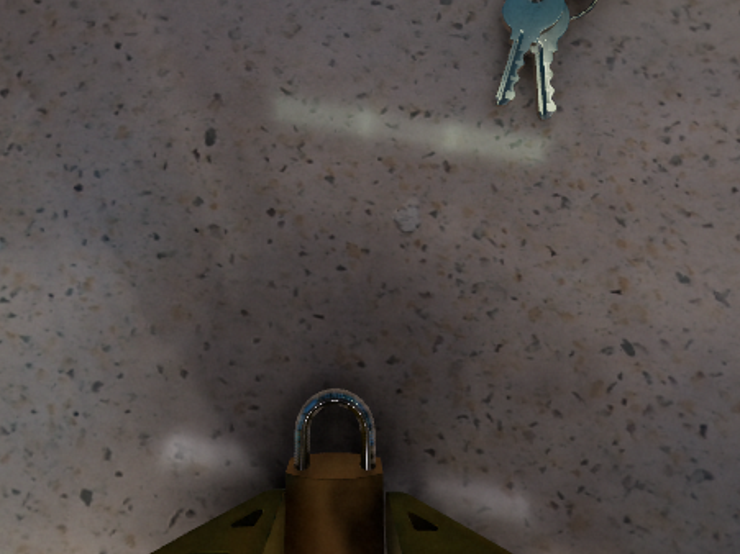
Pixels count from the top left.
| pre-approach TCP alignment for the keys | Right 59 millimetres and up 130 millimetres. |
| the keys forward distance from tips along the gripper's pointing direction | 38 millimetres. |
